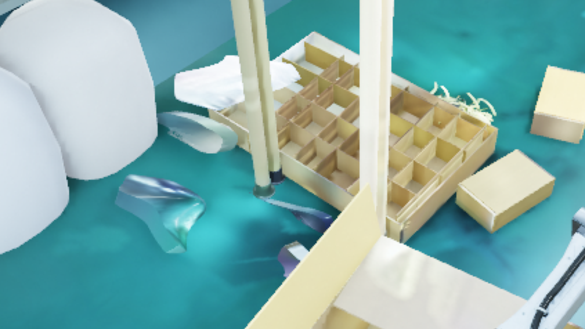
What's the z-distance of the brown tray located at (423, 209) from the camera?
1.50 meters.

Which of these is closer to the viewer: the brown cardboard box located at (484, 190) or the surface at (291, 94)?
The brown cardboard box located at (484, 190) is the nearer one.

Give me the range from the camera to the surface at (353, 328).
Somewhere near 1.30 meters.

